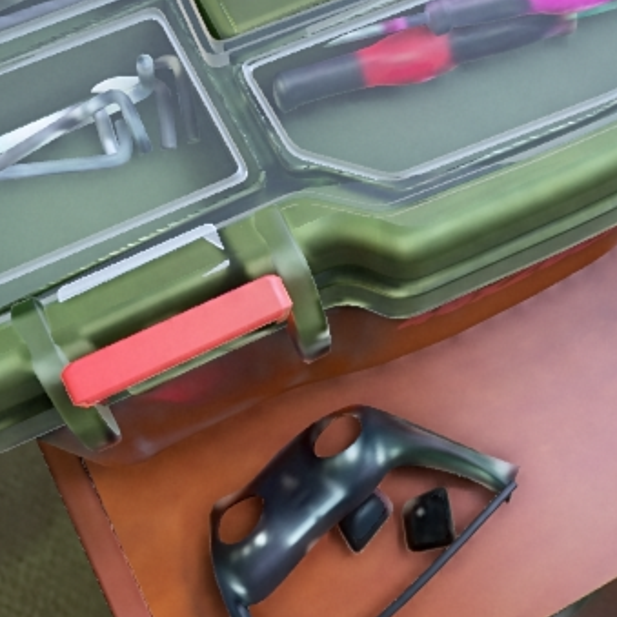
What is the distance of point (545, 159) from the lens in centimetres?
24.0

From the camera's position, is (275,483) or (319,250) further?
(275,483)

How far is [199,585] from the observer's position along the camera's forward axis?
1.295 ft

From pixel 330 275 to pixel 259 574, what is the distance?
174mm

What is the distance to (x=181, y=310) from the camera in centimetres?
23.3

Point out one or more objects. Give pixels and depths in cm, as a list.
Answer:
- green toolbox [99, 170]: 24.0 cm
- small black block [434, 526]: 39.2 cm

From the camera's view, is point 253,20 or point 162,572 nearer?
point 253,20

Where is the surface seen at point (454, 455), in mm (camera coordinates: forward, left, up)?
(393, -62, -63)

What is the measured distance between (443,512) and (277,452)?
76 millimetres

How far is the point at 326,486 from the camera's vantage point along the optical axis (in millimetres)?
390

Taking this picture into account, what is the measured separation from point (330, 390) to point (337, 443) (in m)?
0.024

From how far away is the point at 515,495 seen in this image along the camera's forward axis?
0.404 metres

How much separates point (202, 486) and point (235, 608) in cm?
5.7

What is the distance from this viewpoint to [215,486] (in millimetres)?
408

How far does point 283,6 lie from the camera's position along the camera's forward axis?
257 millimetres

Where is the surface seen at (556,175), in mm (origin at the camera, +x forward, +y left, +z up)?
(239, -64, 34)

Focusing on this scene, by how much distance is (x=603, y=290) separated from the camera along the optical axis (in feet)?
1.424
